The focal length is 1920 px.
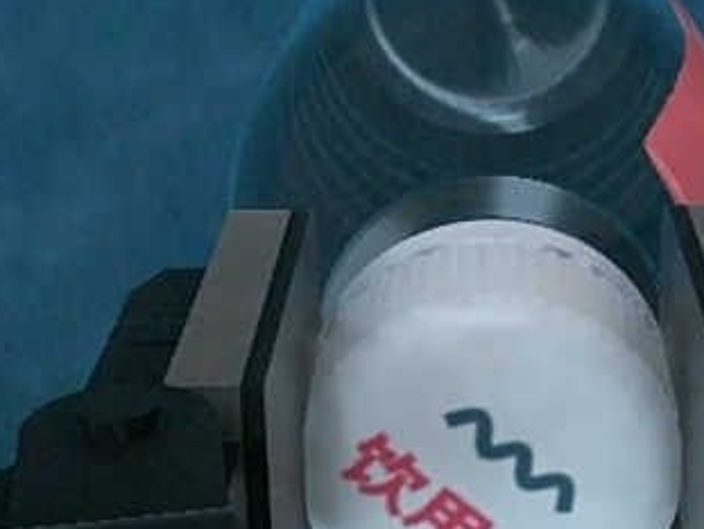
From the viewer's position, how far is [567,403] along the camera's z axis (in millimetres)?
148

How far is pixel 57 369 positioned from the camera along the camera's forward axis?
0.355 metres

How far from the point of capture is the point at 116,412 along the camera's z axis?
4.66 inches

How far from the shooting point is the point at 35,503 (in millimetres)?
111

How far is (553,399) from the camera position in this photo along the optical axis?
148 mm

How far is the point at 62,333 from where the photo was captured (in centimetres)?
35.2

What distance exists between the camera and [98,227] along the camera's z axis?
13.57 inches

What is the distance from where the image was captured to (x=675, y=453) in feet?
0.491
